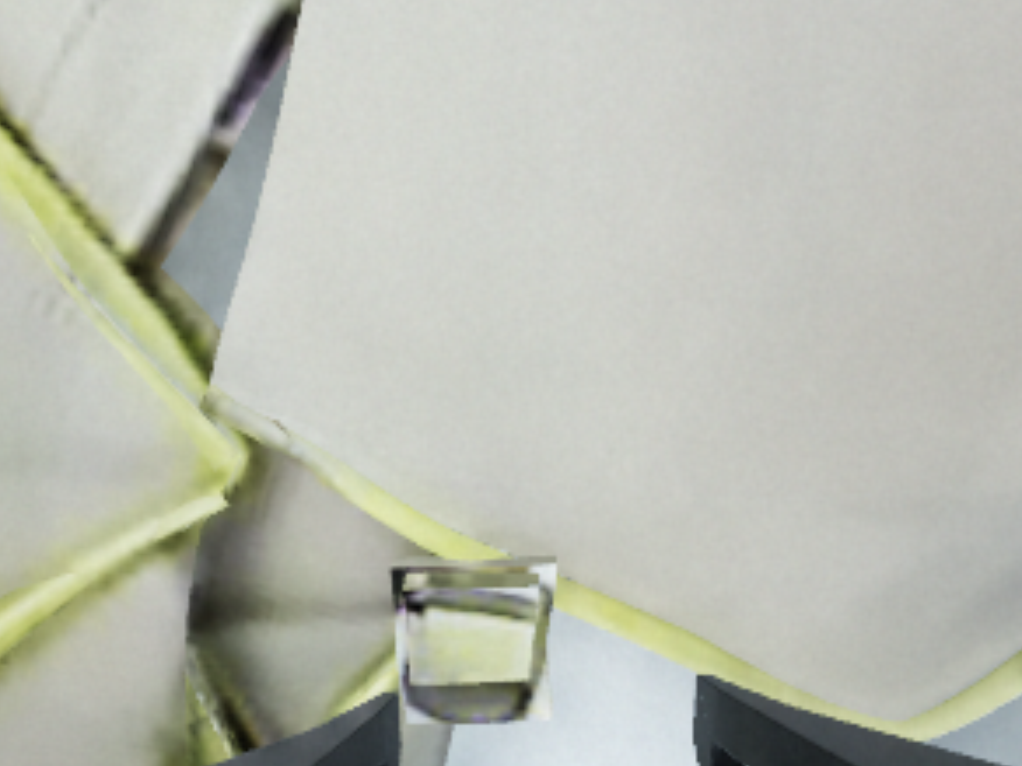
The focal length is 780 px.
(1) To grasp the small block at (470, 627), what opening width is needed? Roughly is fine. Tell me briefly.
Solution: Probably around 0.04m.
